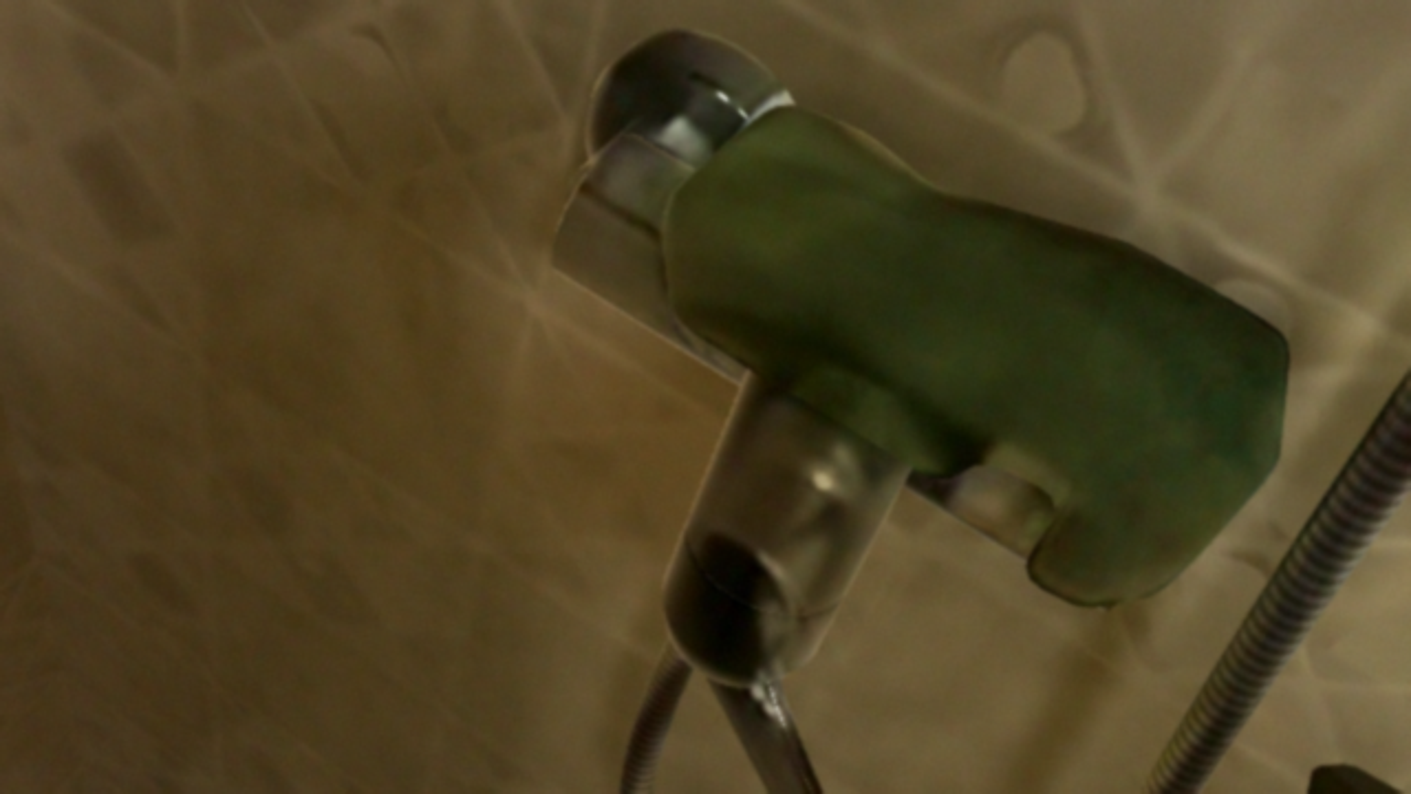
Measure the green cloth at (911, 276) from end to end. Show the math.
Actual span: about 14.1 cm
Edge pixels: (727, 141), (1236, 515)
Span in the image = sqrt((1236 - 727)^2 + (515 - 141)^2) = 632 px
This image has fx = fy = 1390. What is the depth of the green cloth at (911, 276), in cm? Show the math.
Distance = focal length * actual span / span in the image = 1390 * 14.1 / 632 = 31.0 cm
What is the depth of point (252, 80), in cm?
46.8
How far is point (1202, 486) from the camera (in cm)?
29.1
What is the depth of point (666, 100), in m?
0.36
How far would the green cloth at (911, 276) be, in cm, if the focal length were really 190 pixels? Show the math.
Distance = focal length * actual span / span in the image = 190 * 14.1 / 632 = 4.2 cm
